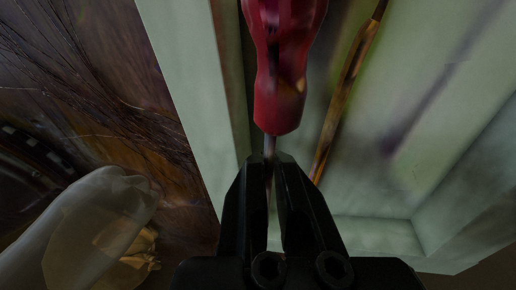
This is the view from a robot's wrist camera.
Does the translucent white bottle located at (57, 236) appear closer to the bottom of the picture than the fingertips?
yes
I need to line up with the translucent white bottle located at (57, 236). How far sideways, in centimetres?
left: 22.5
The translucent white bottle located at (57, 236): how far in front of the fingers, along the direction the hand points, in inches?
1.4
